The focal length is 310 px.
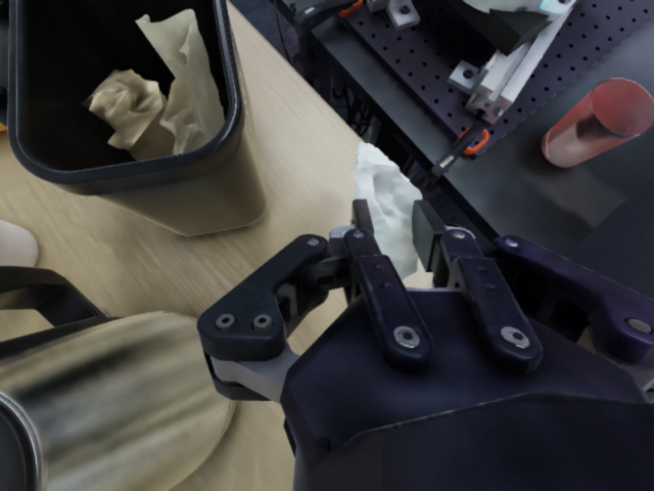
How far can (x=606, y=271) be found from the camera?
3.809ft

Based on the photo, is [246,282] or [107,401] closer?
[246,282]

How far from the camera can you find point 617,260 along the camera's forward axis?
1.171 meters

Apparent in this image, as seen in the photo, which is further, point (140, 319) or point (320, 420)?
point (140, 319)

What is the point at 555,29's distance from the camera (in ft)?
1.219

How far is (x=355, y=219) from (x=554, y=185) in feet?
1.229

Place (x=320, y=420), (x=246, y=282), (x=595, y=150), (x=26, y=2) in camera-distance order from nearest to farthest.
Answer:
(x=320, y=420) → (x=246, y=282) → (x=26, y=2) → (x=595, y=150)

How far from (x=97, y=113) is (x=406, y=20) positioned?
0.395 metres

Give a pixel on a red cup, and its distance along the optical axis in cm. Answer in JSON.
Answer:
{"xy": [623, 106], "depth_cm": 34.5}

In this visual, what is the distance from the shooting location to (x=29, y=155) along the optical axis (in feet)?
0.544

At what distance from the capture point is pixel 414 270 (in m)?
0.174

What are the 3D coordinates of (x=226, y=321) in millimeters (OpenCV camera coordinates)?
(-26, 20, 81)

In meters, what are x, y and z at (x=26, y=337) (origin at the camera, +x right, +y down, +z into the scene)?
(-0.178, 0.054, 0.183)

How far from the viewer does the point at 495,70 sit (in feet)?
1.177

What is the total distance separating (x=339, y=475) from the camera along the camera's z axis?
44 millimetres

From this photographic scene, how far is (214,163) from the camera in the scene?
0.176 meters

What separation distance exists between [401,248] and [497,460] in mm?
137

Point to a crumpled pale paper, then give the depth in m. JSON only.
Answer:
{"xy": [195, 123], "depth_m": 0.207}

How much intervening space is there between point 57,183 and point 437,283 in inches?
7.83
